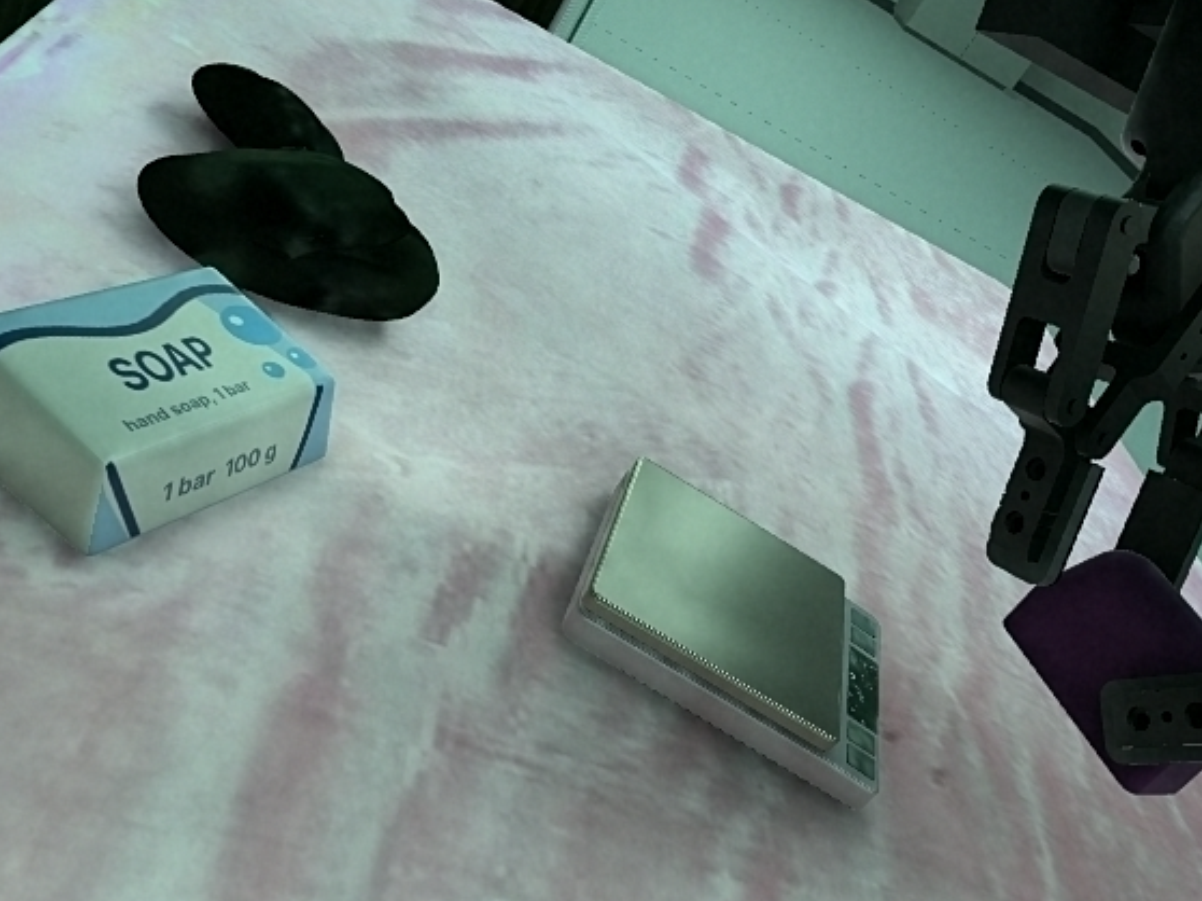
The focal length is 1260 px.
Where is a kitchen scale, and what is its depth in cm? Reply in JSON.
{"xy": [718, 600], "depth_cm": 43.0}
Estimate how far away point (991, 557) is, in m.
0.36
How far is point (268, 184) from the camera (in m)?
0.45
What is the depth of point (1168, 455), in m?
0.39
